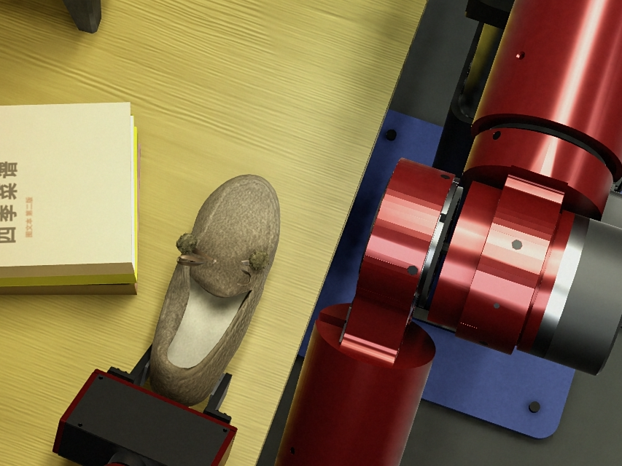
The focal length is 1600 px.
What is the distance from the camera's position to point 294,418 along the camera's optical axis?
1112 millimetres

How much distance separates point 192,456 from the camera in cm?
148.0

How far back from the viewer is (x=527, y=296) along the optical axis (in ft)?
3.299

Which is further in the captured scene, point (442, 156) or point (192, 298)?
point (442, 156)

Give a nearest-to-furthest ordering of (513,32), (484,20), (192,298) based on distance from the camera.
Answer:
(513,32) → (484,20) → (192,298)

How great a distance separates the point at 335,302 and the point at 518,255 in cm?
141.1

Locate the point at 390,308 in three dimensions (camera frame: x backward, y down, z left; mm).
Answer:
(-1054, 50, -52)

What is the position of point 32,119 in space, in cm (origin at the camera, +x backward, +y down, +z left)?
(-160.3, -11.4, 27.8)

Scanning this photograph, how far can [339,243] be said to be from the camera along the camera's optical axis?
2.440 metres

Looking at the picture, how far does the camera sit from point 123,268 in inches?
62.24

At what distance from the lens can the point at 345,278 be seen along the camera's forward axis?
2.423 m

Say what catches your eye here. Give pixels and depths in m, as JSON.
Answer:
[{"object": "dark book", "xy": [119, 290], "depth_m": 1.660}, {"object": "brown slipper", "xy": [249, 209], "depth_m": 1.619}]

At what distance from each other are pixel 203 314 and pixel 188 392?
95 mm

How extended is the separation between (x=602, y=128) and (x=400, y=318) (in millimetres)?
181

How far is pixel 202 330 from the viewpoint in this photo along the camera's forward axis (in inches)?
63.05

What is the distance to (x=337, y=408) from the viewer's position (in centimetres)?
107.9

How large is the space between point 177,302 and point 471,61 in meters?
0.417

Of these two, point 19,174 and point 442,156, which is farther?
point 442,156
